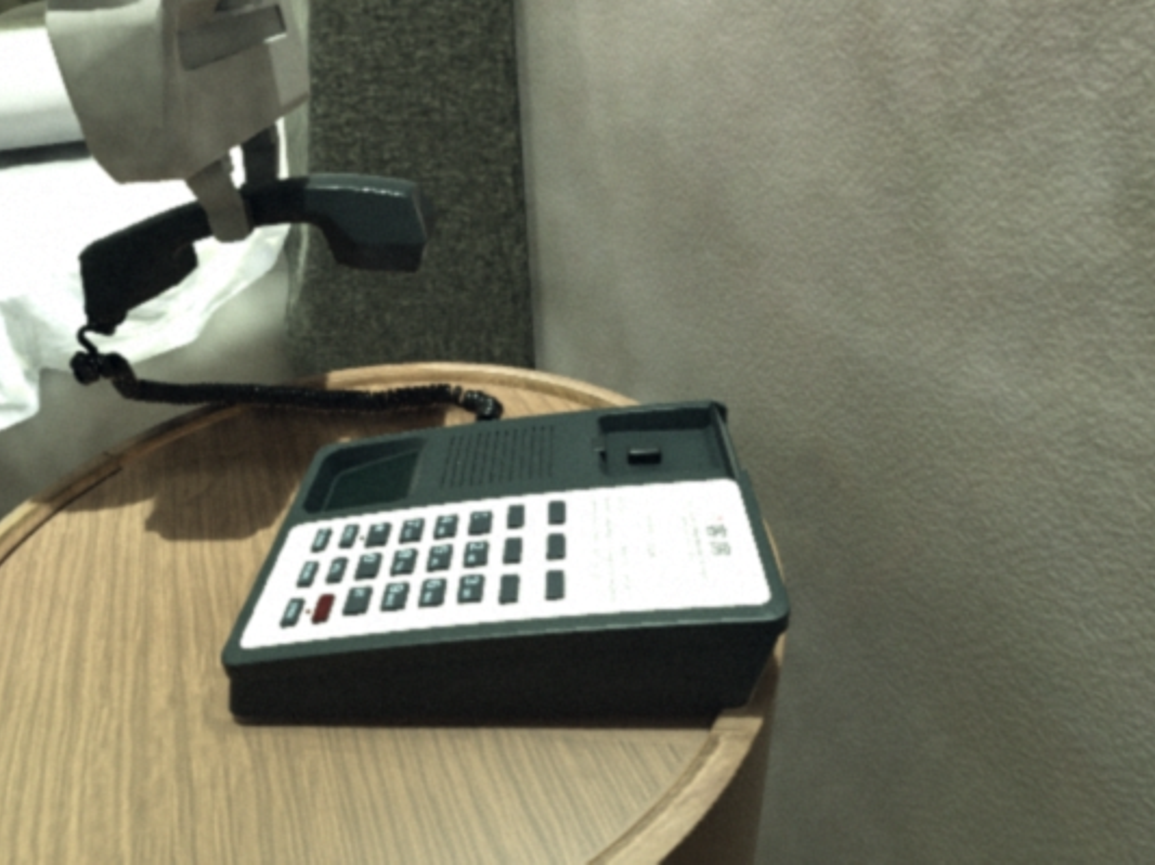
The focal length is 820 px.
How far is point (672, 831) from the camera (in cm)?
26.0
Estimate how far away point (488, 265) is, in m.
0.83
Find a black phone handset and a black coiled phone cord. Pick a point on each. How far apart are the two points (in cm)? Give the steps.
Black phone handset: at (375, 224), depth ≈ 42.6 cm
Black coiled phone cord: at (187, 393), depth ≈ 51.1 cm
Difference across the image ≈ 15.7 cm
Depth difference = 51.1 − 42.6 = 8.5 cm
Total distance = √(difference across the image² + depth difference²) = √(15.7² + 8.5²) = 17.9 cm
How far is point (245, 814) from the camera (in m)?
0.28
